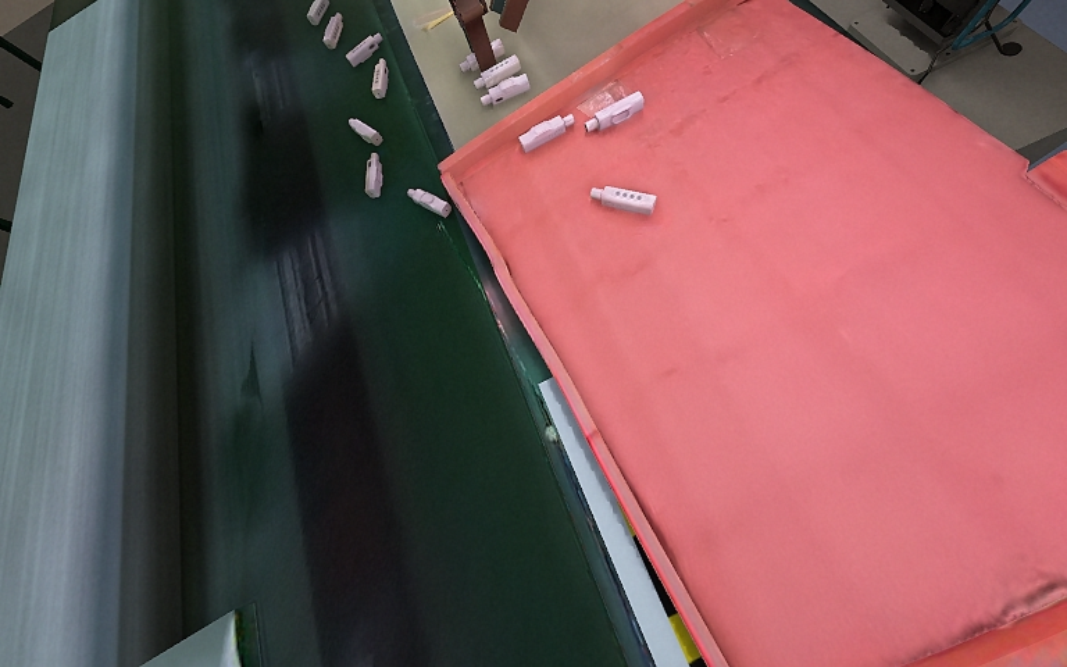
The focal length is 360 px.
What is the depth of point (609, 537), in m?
0.260
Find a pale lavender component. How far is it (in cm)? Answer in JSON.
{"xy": [546, 131], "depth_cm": 34.8}
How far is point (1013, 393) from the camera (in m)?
0.221
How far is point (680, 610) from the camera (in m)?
0.221
